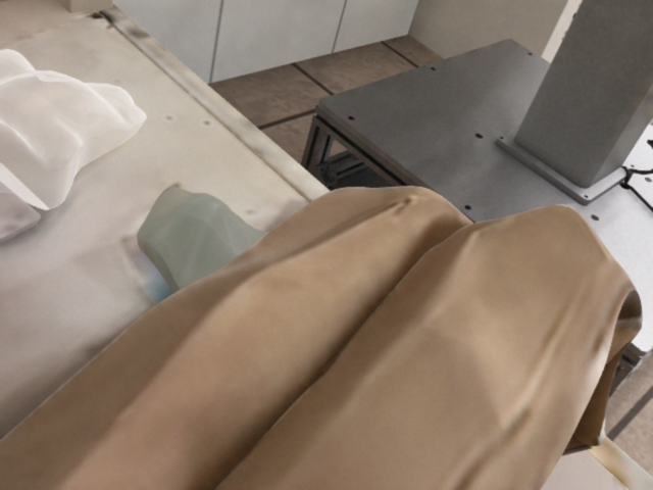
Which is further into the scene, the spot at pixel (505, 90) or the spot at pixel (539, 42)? the spot at pixel (539, 42)
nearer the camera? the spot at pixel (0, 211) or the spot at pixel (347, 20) the spot at pixel (0, 211)
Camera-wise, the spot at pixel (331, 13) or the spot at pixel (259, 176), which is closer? the spot at pixel (259, 176)
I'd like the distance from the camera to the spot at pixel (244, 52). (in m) around 1.68 m
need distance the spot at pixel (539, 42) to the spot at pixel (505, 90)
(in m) around 0.63 m
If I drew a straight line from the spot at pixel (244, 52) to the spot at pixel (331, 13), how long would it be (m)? around 0.27 m
